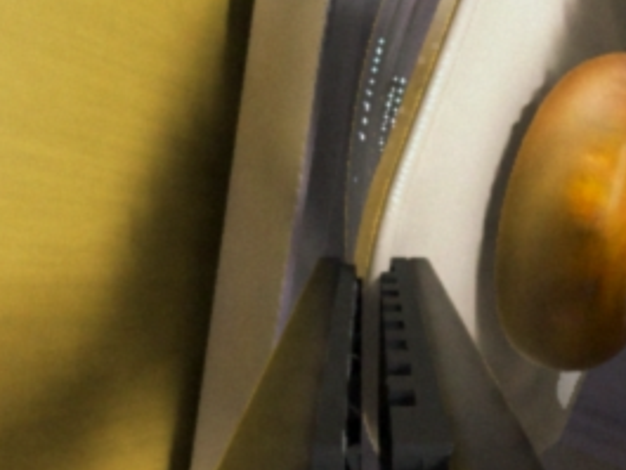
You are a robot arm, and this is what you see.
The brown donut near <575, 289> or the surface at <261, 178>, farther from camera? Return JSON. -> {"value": "surface at <261, 178>"}
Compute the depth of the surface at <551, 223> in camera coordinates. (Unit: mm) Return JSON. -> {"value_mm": 86}
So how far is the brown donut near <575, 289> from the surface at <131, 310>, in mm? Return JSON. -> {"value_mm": 131}
